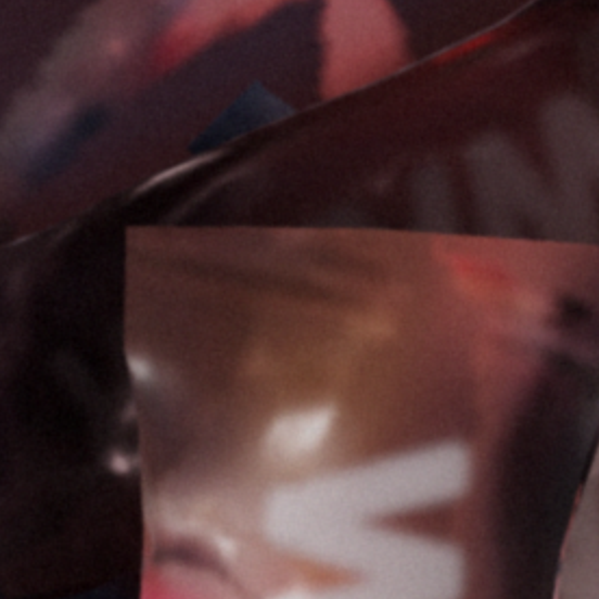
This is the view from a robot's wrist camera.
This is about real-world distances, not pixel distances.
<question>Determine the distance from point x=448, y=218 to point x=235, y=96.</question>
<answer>1.1 in</answer>
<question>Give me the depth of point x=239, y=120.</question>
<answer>5.3 in</answer>
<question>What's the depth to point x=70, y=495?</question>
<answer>5.1 in</answer>
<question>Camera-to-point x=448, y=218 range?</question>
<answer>4.7 in</answer>
